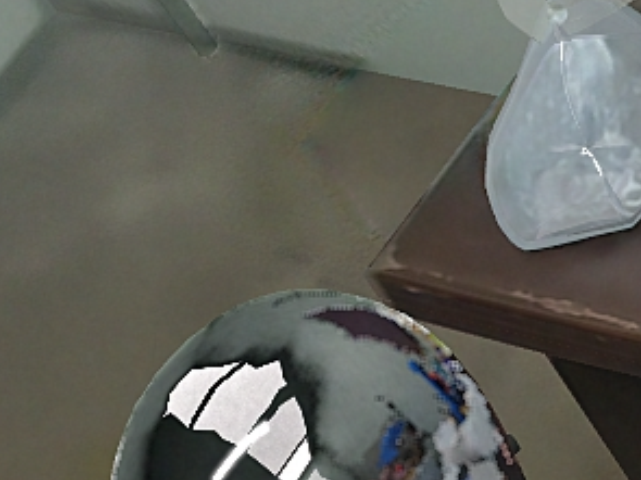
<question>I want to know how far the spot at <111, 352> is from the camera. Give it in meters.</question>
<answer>4.05</answer>
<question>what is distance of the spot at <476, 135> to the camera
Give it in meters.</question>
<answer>2.82</answer>
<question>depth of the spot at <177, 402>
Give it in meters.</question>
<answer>1.60</answer>
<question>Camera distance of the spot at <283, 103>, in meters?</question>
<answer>4.20</answer>
